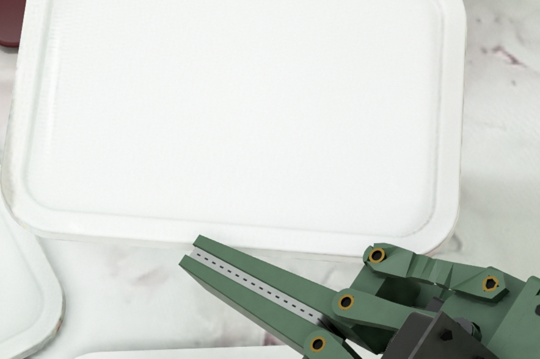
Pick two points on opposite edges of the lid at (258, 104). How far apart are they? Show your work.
Physical size: about 18.1 cm
Edges: (12, 86), (462, 120)
Size in the image = sqrt((462 - 12)^2 + (120 - 86)^2) = 451 px
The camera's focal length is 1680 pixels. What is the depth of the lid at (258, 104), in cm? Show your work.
Depth = focal length * physical size / size in the image = 1680 * 18.1 / 451 = 67.4 cm
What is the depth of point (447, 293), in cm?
60.8
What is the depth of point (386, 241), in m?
0.652
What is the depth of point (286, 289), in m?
0.609
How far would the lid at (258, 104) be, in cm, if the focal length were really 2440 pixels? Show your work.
Depth = focal length * physical size / size in the image = 2440 * 18.1 / 451 = 97.9 cm
